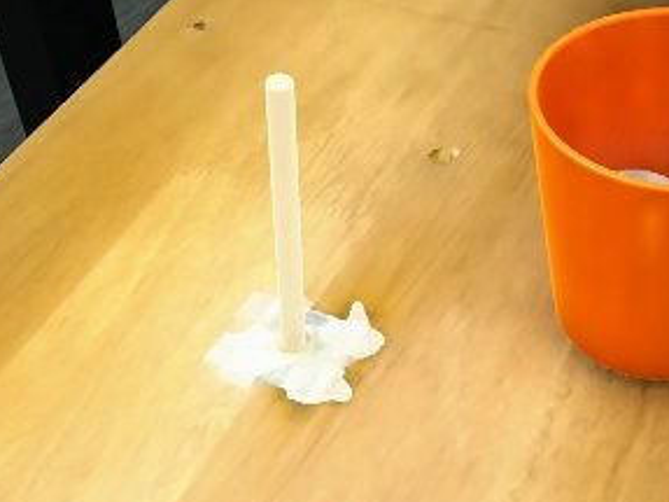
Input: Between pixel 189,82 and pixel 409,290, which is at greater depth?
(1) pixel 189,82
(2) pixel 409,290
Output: (1) pixel 189,82
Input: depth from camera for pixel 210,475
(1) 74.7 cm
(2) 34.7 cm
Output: (2) 34.7 cm
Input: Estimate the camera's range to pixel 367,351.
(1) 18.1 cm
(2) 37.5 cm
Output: (2) 37.5 cm
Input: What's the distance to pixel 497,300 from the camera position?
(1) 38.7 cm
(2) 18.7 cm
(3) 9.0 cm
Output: (1) 38.7 cm
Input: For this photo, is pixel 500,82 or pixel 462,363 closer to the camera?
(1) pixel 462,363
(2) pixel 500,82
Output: (1) pixel 462,363
